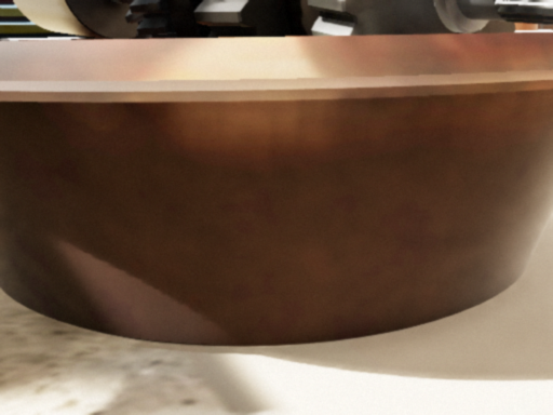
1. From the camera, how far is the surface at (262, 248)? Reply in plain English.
The surface at (262, 248) sits 0.235 metres from the camera.
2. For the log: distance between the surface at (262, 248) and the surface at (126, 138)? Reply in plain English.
Measured point to point, the surface at (262, 248) and the surface at (126, 138) are 0.061 metres apart.
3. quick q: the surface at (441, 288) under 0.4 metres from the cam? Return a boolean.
true
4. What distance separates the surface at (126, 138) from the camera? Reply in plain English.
The surface at (126, 138) lies at roughly 0.215 metres from the camera.
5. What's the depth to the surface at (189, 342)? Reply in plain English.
The surface at (189, 342) is at a depth of 0.263 metres.
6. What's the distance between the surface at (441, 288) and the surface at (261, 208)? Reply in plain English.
Measured in 3D, the distance from the surface at (441, 288) to the surface at (261, 208) is 0.090 metres.
